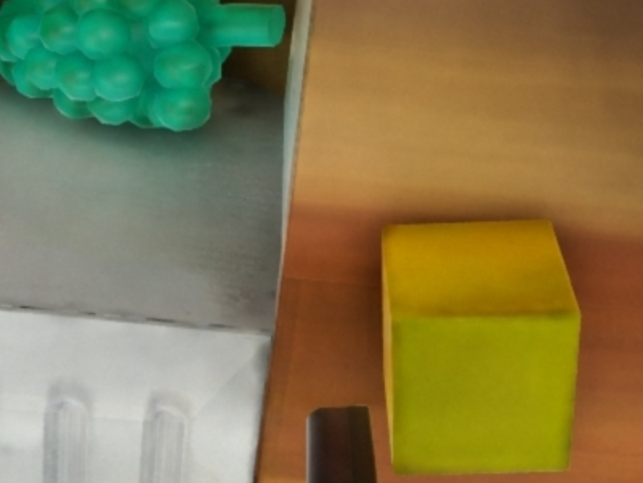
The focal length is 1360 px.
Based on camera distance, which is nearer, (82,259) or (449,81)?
(449,81)

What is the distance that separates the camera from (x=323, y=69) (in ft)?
0.708

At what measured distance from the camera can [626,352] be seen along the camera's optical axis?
0.804 ft

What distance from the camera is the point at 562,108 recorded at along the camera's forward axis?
22.0 centimetres

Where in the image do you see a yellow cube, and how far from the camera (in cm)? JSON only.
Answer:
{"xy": [494, 368], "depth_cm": 21.0}

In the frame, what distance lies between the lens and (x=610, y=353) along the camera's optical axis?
0.805ft

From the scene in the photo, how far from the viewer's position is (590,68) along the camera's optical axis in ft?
0.710

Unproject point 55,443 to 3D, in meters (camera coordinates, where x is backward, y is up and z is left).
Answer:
(-0.257, -0.038, 0.051)

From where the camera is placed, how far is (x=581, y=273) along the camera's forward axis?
0.236 metres

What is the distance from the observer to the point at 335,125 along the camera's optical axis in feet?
0.725

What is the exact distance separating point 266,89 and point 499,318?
13.8cm

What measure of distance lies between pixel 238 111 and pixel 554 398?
0.424 feet

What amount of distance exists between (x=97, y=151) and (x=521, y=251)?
0.109 metres

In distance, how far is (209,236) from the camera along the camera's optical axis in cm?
26.7

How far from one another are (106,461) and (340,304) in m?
0.057

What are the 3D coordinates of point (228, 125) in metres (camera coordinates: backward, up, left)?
(-0.309, 0.026, 0.021)

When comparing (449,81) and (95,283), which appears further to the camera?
(95,283)

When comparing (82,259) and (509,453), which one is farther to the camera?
(82,259)

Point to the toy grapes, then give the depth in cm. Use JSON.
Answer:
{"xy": [93, 40], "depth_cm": 28.2}
